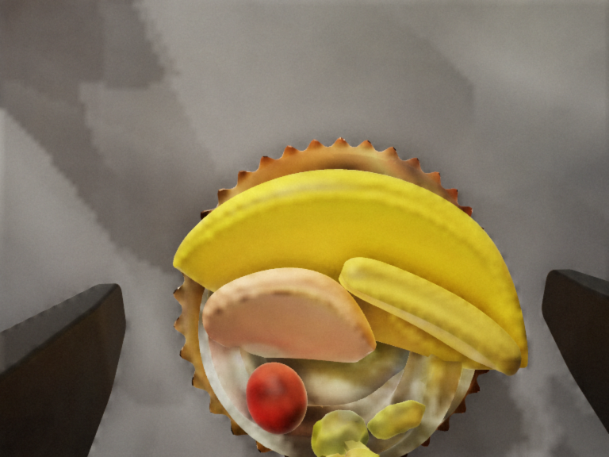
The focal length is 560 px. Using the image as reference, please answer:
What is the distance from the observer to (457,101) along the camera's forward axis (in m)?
0.154

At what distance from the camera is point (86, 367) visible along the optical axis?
0.298 ft

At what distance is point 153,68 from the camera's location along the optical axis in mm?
150

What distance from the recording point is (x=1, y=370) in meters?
0.070

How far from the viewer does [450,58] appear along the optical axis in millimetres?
154

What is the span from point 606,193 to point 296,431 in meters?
0.113

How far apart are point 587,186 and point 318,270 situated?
0.334 feet

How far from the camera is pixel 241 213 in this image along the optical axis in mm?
86

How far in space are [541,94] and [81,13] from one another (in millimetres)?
128

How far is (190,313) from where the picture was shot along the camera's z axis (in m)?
0.110

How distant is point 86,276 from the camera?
0.481 ft

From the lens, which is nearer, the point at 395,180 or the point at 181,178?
the point at 395,180

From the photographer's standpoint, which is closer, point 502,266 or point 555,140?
point 502,266

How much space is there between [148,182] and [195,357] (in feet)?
0.188

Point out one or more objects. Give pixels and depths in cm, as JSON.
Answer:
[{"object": "cupcake", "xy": [327, 335], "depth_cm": 8.9}]

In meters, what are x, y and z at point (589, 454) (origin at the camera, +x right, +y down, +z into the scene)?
(0.078, 0.061, 0.152)

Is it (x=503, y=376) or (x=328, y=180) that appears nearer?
(x=328, y=180)

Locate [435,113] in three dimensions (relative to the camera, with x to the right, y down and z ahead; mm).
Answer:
(36, -32, 153)
